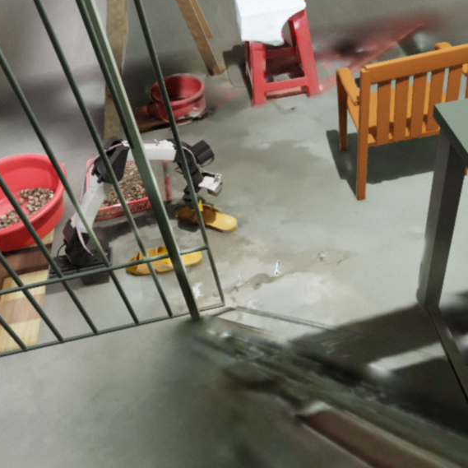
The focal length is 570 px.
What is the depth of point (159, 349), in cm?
178.4
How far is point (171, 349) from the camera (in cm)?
178.0
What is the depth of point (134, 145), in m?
1.322
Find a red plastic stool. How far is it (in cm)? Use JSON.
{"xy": [303, 35], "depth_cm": 255.1}
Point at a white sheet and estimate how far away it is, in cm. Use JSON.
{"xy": [275, 7], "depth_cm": 242.4}
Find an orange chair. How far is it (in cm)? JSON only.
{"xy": [401, 108], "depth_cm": 195.9}
